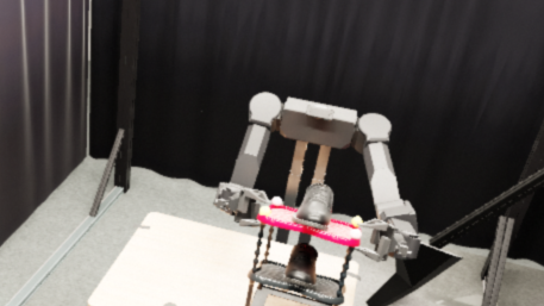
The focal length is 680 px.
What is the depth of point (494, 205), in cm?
297.5
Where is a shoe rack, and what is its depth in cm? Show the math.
Position in the image: (325, 294)
Edge pixels: (253, 265), (346, 288)
Span in pixels = √((346 - 253)² + (288 - 265)²) = 96 px
Physical span ≈ 29.6 cm
Distance = focal length · physical span / span in pixels = 680 · 29.6 / 96 = 209.7 cm
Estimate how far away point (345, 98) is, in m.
3.631
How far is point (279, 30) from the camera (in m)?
3.542
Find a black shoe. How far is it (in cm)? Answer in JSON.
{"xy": [299, 269], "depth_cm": 191.7}
